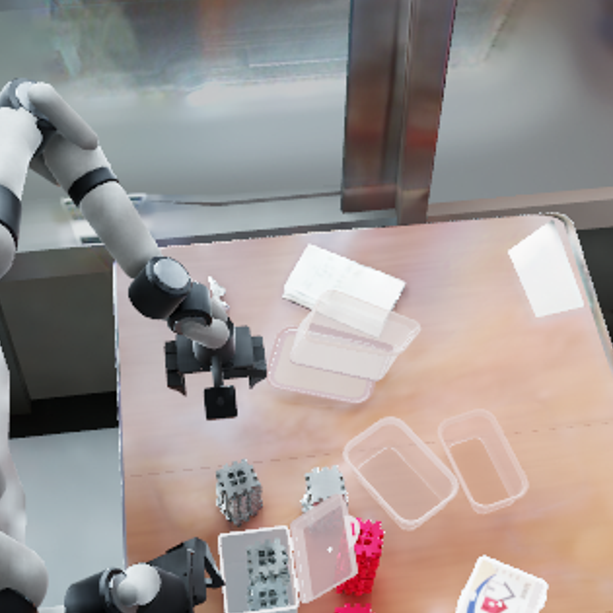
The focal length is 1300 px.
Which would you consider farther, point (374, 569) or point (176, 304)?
point (374, 569)

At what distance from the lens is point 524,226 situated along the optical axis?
89.73 inches

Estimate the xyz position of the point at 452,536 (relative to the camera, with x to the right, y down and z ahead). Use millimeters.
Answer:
(216, 338, 1935)

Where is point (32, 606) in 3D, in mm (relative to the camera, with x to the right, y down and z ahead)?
(-294, 321, 1428)

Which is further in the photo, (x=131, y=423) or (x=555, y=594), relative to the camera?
(x=131, y=423)

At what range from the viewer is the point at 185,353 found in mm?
1772

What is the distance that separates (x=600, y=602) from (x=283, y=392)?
1.899 ft

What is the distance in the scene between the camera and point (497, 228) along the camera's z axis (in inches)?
89.64

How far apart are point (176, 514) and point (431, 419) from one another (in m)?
0.421

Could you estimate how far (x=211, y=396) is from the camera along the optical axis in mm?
1715

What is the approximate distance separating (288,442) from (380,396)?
0.167m

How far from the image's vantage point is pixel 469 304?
2181 millimetres

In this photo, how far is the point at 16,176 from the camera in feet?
5.102

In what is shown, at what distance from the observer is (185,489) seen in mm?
1982

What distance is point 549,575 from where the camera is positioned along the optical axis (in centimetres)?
189.8

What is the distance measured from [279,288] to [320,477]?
418 mm

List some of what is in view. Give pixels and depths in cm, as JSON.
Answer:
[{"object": "clear plastic bowl", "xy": [394, 485], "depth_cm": 198.3}, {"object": "translucent plastic box lid", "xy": [320, 569], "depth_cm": 179.6}, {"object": "clear plastic container lid", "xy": [279, 370], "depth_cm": 210.5}, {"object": "clear plastic tub", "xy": [481, 483], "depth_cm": 198.4}]

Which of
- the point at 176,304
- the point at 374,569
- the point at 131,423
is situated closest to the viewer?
the point at 176,304
